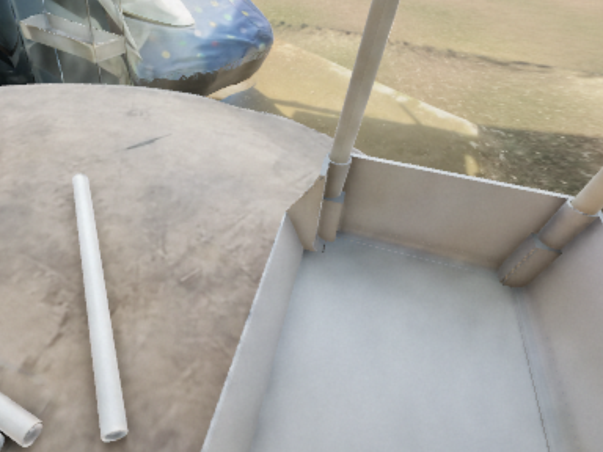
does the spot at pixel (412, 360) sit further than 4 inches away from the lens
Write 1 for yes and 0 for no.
1
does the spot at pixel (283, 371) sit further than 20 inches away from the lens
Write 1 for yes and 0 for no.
0
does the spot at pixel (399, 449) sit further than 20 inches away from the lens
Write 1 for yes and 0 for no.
0
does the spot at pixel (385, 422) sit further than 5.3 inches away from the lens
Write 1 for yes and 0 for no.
1
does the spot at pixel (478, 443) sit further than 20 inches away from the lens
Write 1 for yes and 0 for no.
0
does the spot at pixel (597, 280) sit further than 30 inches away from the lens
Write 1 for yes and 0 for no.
0
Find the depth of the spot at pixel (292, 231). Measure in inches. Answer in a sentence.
The z-distance from the camera to the spot at pixel (292, 231) is 11.6 inches.
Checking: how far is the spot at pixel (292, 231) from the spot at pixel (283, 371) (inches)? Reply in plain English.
Straight-line distance, the spot at pixel (292, 231) to the spot at pixel (283, 371): 4.2 inches.
